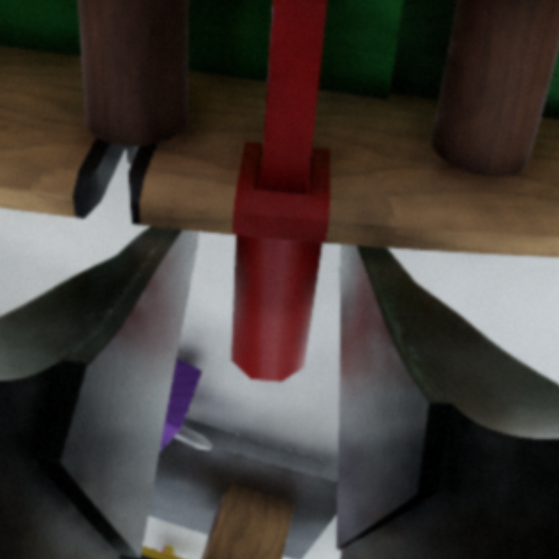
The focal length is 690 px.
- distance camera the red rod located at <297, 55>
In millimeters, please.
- I'd say 99 millimeters.
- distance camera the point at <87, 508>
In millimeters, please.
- I'd say 78 millimeters.
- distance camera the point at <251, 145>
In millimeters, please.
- I'd say 126 millimeters.
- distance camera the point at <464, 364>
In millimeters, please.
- I'd say 77 millimeters.
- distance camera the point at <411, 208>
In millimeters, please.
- I'd say 116 millimeters.
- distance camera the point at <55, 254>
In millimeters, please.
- I'd say 205 millimeters.
